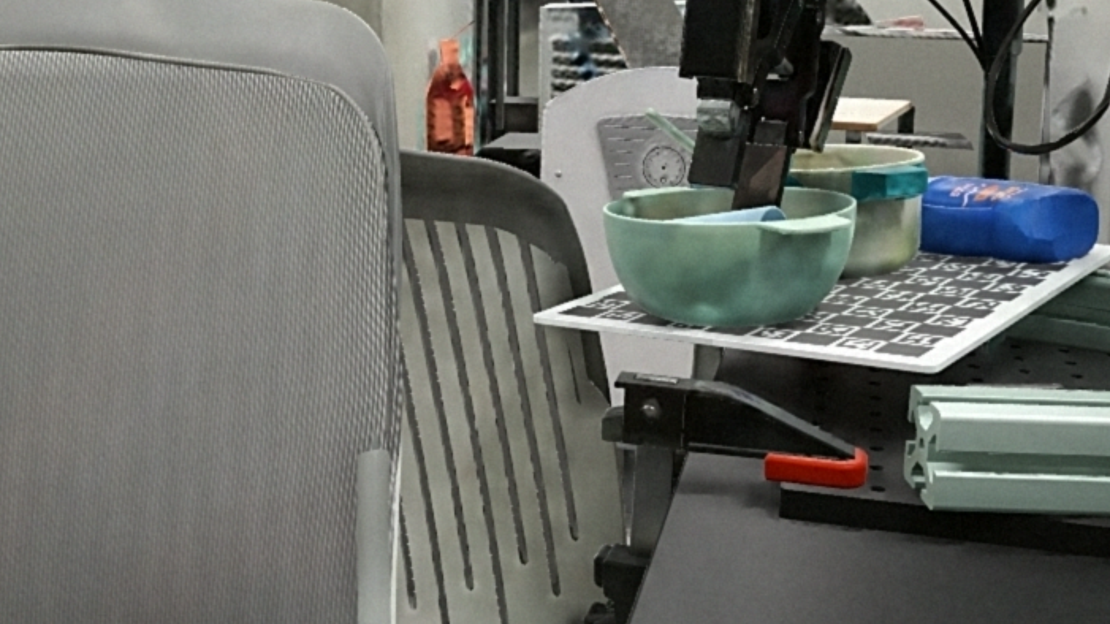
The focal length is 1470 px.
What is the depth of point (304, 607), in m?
0.506
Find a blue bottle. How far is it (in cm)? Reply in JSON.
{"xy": [993, 219], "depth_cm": 79.7}
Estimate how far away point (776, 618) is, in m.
0.503
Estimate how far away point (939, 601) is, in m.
0.520
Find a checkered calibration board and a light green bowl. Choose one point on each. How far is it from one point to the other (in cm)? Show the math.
Checkered calibration board: at (982, 293), depth ≈ 72.2 cm
Light green bowl: at (738, 274), depth ≈ 65.2 cm
Offset in the image plane ≈ 13.5 cm
Depth offset = 72.2 - 65.2 = 7.0 cm
Distance = √(offset in the image plane² + depth offset²) = √(13.5² + 7.0²) = 15.2 cm
